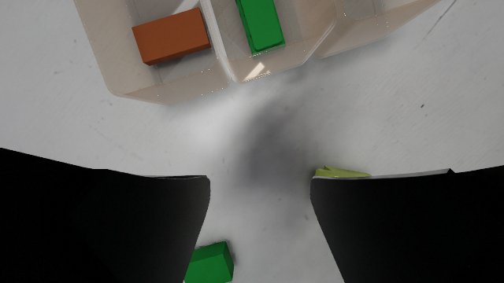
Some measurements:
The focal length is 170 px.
Operator: Sighting down the gripper, is the brown toy brick near [176, 27] within 4 cm of that line?
Robot: No.
Operator: Left or right of the claw is the yellow green toy brick near [331, 169]?
Robot: Right for the yellow green toy brick near [331, 169].
Operator: How far forward is the brown toy brick near [176, 27], measured from the fingertips along where the gripper points, in cm?
Robot: Roughly 11.6 cm.
Operator: Is the spot at [128, 140] on the gripper's right or left side?
Robot: left
Operator: Please report the left/right offset of the spot at [26, 151] from the gripper. Measure in cm.
Robot: Roughly 24.9 cm left.
Operator: how far do I still have to push forward to be even with the yellow green toy brick near [331, 169]
Measure in cm.
Robot: About 6.5 cm.
